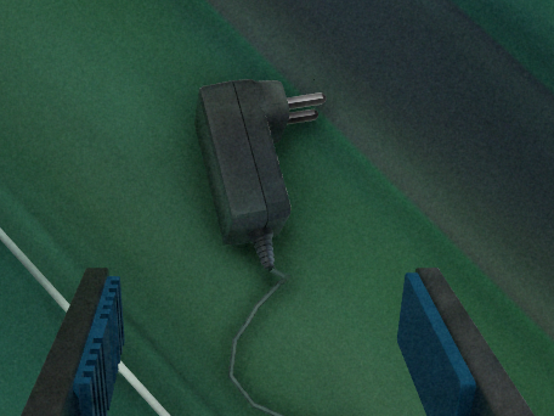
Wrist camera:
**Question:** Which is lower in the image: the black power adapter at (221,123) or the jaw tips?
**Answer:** In the image, the jaw tips appear lower than the black power adapter at (221,123).

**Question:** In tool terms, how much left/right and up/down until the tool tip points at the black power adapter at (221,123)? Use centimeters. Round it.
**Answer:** Move the gripper 1 centimeter left and 2 centimeters up.

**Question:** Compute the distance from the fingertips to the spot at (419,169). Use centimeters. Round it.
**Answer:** 16 centimeters.

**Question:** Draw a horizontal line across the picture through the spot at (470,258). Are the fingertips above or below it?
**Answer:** In the picture, the fingertips are below the spot at (470,258).

